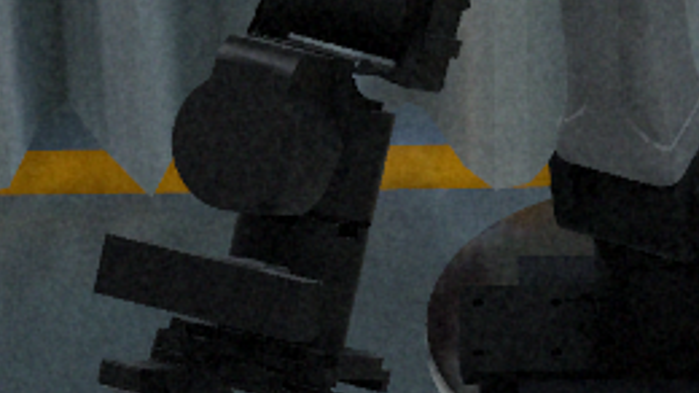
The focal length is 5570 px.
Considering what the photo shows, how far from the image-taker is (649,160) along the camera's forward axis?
2.696 meters

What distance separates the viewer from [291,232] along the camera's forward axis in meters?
2.342

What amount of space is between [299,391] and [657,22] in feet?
1.255

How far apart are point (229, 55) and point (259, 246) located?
0.100 metres

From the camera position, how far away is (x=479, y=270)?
2.972 metres

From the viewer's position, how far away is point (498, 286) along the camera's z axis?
9.398 ft

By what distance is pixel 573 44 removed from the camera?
266.4 cm

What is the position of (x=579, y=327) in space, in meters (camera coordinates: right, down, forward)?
(0.117, 0.066, 2.836)

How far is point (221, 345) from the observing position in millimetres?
2326

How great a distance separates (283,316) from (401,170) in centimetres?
201.3

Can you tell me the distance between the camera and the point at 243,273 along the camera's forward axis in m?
2.273

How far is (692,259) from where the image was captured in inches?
108.55

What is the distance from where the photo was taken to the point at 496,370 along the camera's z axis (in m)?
2.811

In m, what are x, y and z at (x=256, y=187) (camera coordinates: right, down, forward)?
(-0.038, -0.004, 2.278)

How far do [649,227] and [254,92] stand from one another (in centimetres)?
48.8

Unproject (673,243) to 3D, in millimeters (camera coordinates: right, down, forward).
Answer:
(159, 23, 2728)

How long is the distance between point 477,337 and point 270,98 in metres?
0.574

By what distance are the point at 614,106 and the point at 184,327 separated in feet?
1.320
